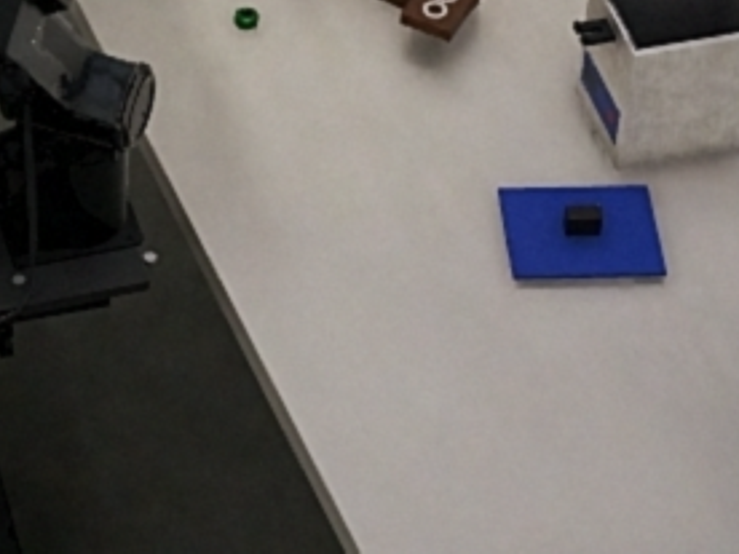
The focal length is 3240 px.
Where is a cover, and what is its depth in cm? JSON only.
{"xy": [566, 228], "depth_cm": 235.5}
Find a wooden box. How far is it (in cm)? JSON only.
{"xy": [424, 4], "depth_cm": 248.6}
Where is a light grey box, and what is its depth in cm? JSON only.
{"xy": [646, 100], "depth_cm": 238.6}
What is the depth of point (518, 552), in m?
2.150
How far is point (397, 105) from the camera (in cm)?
246.7
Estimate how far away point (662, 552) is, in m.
2.157
